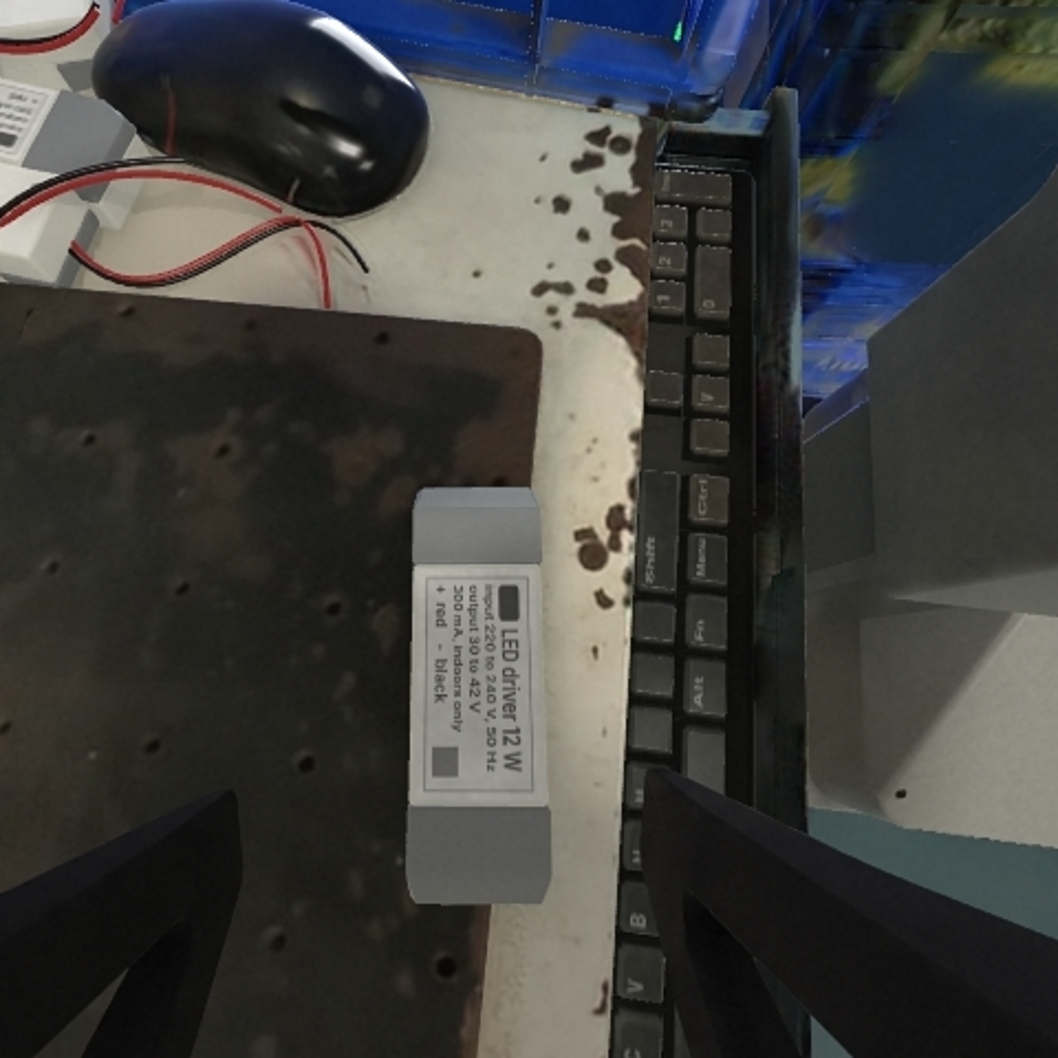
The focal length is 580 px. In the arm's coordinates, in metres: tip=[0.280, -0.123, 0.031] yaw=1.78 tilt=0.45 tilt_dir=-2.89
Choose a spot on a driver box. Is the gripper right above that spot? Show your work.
Driver box: pixel (486, 638)
Spot straight below the gripper: (452, 764)
Gap right in the image: about 0.008 m
Gap up in the image: about 0.027 m
Image right, in the arm's axes = (cos(yaw), sin(yaw)) = (cos(1.78), sin(1.78)) = (-0.208, 0.978)
Image up, in the arm's axes = (-sin(yaw), cos(yaw)) = (-0.978, -0.208)
Move = gap right * image right + gap up * image up = 0.008 * (-0.208, 0.978) + 0.027 * (-0.978, -0.208) = (-0.028, 0.002) m
Goal = tip + move = (0.280, -0.123) + (-0.028, 0.002) = (0.252, -0.121) m
Length of the move = sqrt((-0.028)^2 + 0.002^2) = 0.028 m
Lined up (within 0.02 m)? 0.028 >= 0.02, so no
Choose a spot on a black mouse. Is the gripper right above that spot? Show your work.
Black mouse: pixel (232, 71)
Spot straight below the gripper: (452, 764)
Gap right in the image: about -0.066 m
Gap up in the image: about 0.194 m
Image right, in the arm's axes = (cos(yaw), sin(yaw)) = (cos(1.78), sin(1.78)) = (-0.208, 0.978)
Image up, in the arm's axes = (-sin(yaw), cos(yaw)) = (-0.978, -0.208)
Move = gap right * image right + gap up * image up = -0.066 * (-0.208, 0.978) + 0.194 * (-0.978, -0.208) = (-0.176, -0.105) m
Goal = tip + move = (0.280, -0.123) + (-0.176, -0.105) = (0.104, -0.228) m
Length of the move = sqrt((-0.176)^2 + (-0.105)^2) = 0.205 m
Lined up (within 0.02 m)? 0.205 >= 0.02, so no
